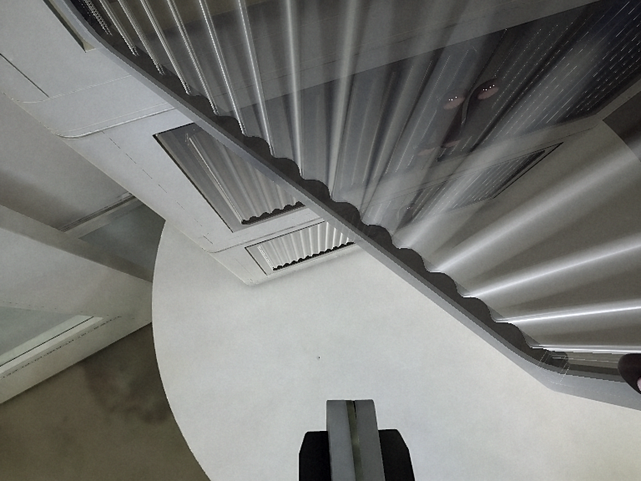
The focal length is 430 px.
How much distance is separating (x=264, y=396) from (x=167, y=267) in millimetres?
267

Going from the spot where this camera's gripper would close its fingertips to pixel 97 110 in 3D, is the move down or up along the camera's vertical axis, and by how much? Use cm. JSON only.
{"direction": "up", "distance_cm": 10.0}

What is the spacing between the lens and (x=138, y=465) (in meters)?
1.31

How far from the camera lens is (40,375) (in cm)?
128.0

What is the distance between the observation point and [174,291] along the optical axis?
0.71 m

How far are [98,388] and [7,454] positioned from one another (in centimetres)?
32.0

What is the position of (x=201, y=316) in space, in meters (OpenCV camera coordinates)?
(-0.196, 0.124, 0.703)

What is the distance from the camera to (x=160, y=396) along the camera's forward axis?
1355 millimetres

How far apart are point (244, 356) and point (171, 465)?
0.86m

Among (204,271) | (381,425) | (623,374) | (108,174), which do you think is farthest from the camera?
(204,271)

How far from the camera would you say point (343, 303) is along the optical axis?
0.71 meters

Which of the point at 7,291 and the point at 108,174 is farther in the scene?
the point at 7,291

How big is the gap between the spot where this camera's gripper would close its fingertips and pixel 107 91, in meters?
0.15

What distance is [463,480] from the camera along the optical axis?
0.65m

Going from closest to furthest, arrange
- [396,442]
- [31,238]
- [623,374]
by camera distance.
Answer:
1. [623,374]
2. [396,442]
3. [31,238]

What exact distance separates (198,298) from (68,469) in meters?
1.02

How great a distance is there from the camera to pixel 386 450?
0.315 ft

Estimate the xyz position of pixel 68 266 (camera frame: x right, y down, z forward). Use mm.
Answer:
(-436, 46, 739)

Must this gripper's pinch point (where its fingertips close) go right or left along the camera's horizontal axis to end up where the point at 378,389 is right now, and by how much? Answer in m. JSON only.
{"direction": "right", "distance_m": 0.084}

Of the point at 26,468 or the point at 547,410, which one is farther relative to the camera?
the point at 26,468

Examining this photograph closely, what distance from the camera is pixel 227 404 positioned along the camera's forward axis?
0.67 m

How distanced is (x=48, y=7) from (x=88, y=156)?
9.5cm

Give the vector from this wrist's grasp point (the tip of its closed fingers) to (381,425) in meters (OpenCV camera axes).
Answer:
(0.088, 0.244, 0.557)

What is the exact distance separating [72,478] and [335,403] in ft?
5.17

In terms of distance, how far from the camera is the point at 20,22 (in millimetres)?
132

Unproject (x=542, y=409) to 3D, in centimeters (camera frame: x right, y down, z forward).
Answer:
(35.0, 26.7, 67.3)
